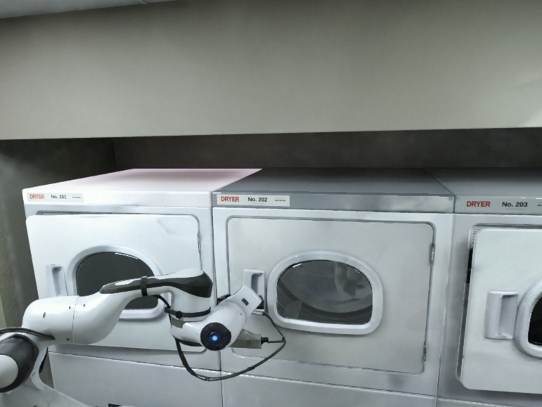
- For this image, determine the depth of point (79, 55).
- 1.26 metres
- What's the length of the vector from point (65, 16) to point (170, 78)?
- 0.37 metres
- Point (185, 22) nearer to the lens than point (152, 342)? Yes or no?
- yes
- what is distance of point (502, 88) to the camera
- 1.04 metres
